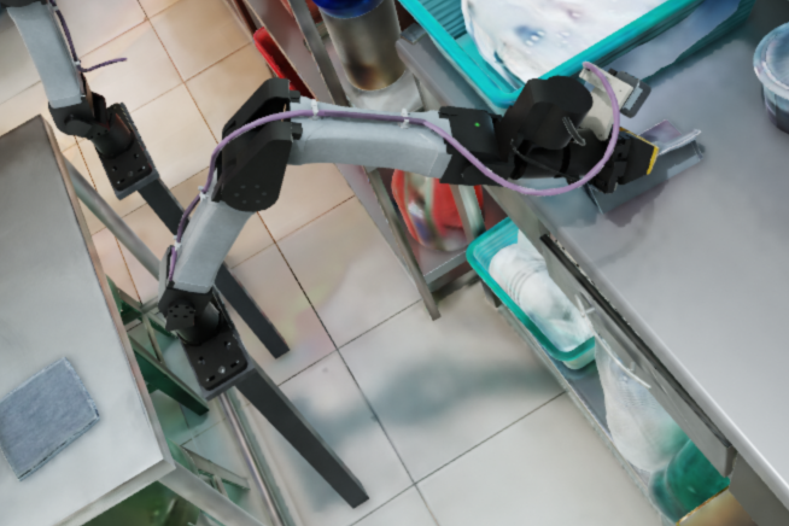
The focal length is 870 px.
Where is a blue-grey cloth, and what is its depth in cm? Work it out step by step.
Pixel: (53, 398)
Edge pixels: (0, 447), (84, 387)
Span in the image = sqrt((84 - 0)^2 + (447 - 387)^2) = 103 px
Physical span ≈ 14.4 cm
Depth = focal length * physical span / span in the image = 870 * 14.4 / 103 = 121.6 cm
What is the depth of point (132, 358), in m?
1.30
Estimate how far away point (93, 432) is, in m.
1.22
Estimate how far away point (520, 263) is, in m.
1.73
